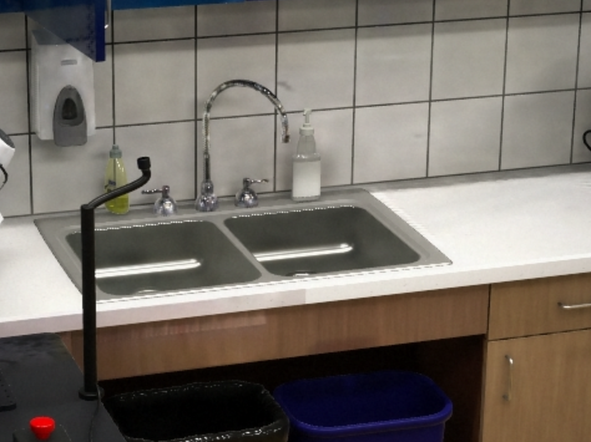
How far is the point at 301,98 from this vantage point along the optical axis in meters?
4.655

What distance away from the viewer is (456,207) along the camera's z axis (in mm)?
4633

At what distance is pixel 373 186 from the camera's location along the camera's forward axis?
4.776 metres

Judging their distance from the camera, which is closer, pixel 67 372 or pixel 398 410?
pixel 67 372

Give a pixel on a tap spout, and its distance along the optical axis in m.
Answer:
[254, 86], 4.415 m

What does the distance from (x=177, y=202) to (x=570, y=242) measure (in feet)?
3.098

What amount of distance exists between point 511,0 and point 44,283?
1428 millimetres

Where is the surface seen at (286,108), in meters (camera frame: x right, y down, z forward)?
(-0.023, -0.272, 4.650)

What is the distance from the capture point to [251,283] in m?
4.118

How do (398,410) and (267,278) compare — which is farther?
(398,410)

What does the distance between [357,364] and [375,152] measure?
0.527 metres

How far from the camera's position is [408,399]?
4576mm

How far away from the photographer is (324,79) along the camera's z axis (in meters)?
4.659

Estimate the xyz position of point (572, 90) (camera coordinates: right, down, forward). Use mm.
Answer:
(705, -333, 4900)

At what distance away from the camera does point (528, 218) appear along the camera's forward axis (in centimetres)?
456.5

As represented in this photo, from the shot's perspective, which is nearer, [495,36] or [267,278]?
[267,278]

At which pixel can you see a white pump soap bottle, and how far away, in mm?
[309, 168], 4615 mm

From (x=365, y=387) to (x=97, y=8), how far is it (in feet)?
4.456

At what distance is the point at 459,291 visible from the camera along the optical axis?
428.0 cm
